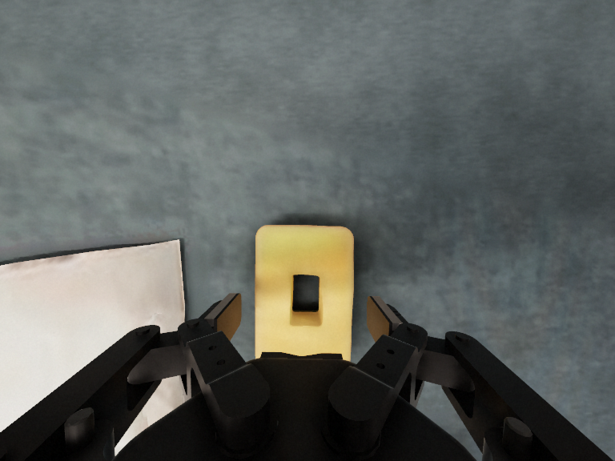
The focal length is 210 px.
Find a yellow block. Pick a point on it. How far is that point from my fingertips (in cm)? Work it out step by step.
Where the fingertips would meet: at (304, 305), depth ≈ 14.6 cm
Yellow block: at (300, 337), depth ≈ 15.2 cm
Forward = object depth - fingertip depth = 15.2 - 14.6 = 0.6 cm
Right of the fingertips ≈ -0.3 cm
Down from the fingertips ≈ 2.7 cm
Total distance = √(forward² + right² + down²) = √(0.6² + (-0.3)² + 2.7²) = 2.8 cm
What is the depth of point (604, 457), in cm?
4.5
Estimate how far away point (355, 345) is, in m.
0.180
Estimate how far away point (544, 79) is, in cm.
16.4
